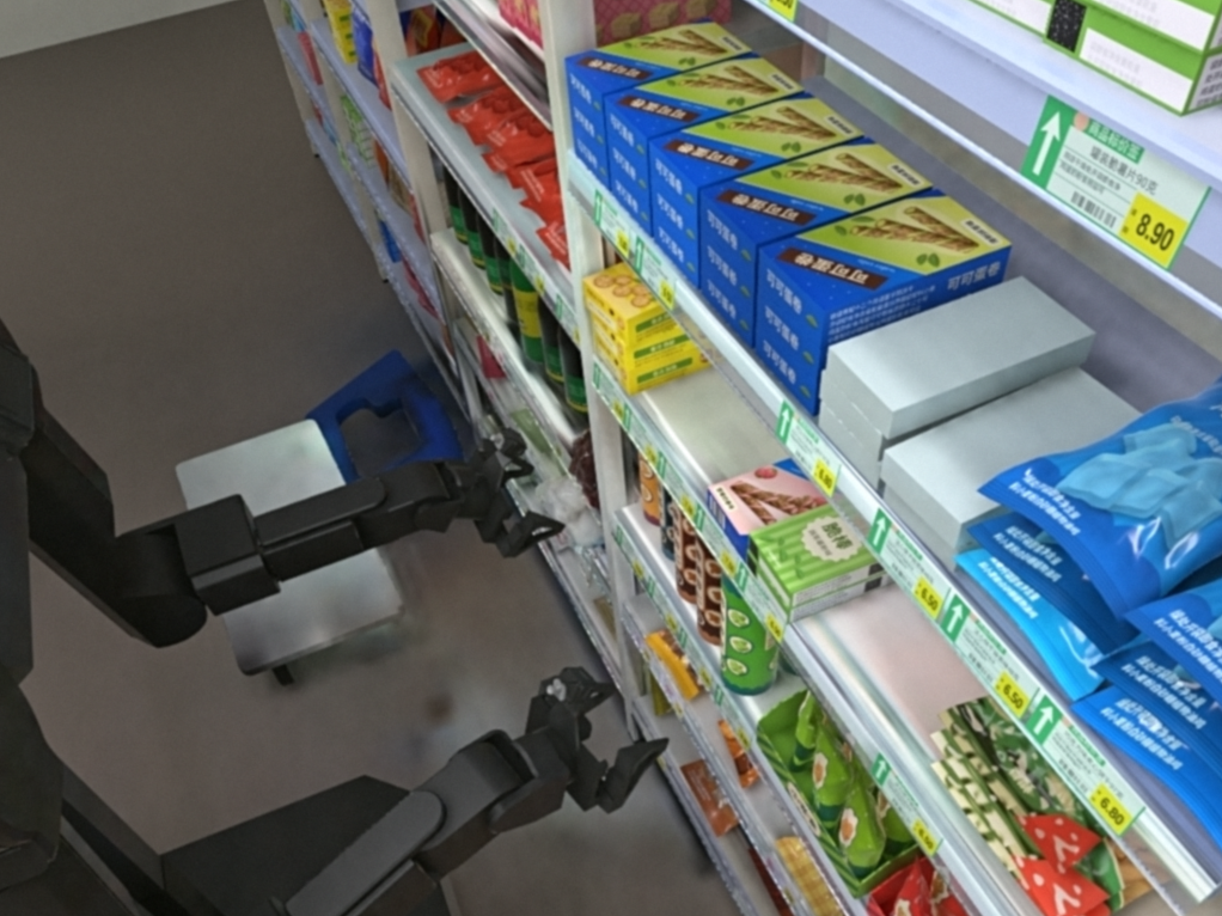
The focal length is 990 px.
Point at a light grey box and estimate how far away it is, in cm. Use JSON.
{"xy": [970, 343], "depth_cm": 64.8}
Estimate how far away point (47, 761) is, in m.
0.609
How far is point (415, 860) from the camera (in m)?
0.858
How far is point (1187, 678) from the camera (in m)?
0.495
